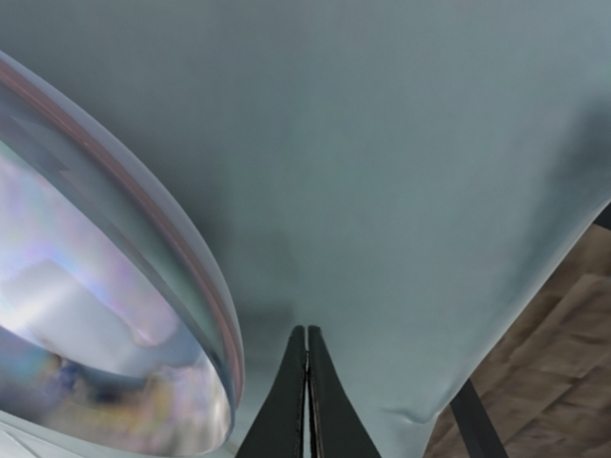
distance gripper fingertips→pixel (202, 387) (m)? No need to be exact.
0.08
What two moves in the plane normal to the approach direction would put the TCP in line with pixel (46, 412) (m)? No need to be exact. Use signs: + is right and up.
-0.19, -0.11
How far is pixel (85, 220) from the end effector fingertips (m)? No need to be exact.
0.10
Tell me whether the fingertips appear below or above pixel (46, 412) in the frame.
above
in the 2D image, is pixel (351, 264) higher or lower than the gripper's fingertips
higher
